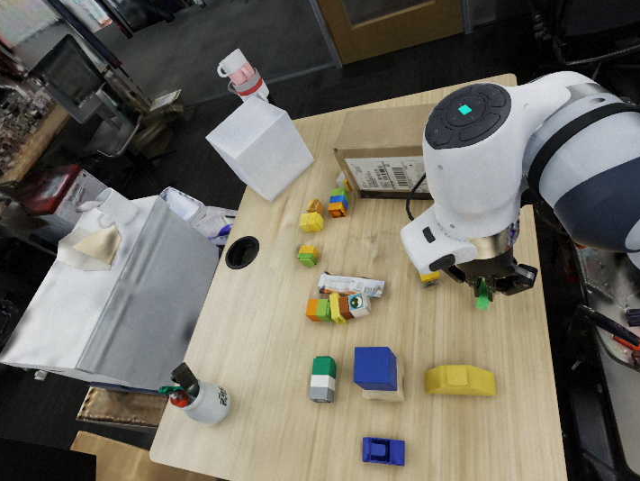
> From where this photo was taken, how far away is the white mug seen at column 126, row 209? [mm]
1064 millimeters
> I want to know how far the large white-grey box seen at column 65, row 321 is from the camera. [mm]
966 millimeters
> If I'm looking through this camera, how far away is the yellow arched block seen at column 461, row 376? [mm]
529 millimeters
> Taking pixel column 428, row 421 as the reference, how far behind it is pixel column 618, row 53 in depth? [mm]
959 millimeters
> Can you tell me which is farther away, pixel column 519, row 106 or pixel column 491, row 417?
pixel column 491, row 417
> Pixel column 622, row 430 vs pixel column 528, row 131: how much deeper into the scene is the first? [mm]
252 millimeters
> depth of pixel column 452, row 144
[mm]
307 millimeters
